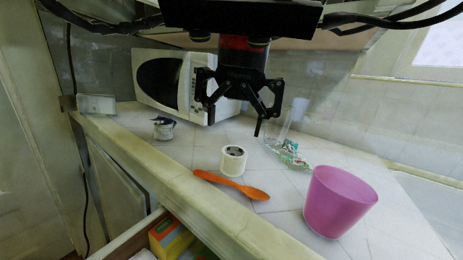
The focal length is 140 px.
Prompt: How wide is the tape roll from the gripper's point of view in centimetres? Answer in JSON.
Response: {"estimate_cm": 5.4}

Prompt: I want to know how far the orange spoon at (206,175) is from the pink plastic cup at (334,187). Give it in centimetres. Answer in JSON.
Response: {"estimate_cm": 22.8}

Prompt: Looking at this picture, how long is the pink plastic cup at (334,187) in centimetres? Answer in JSON.
Response: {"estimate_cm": 10.4}

Prompt: In this image, which is closer: the tape roll or the cabinet door at (116,192)? Answer in JSON.
Response: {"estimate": "tape roll"}

Prompt: Estimate the true distance between the tape roll at (231,161) and the cabinet door at (116,192). Give it in centimetres. Answer in JSON.
Response: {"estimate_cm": 47.5}

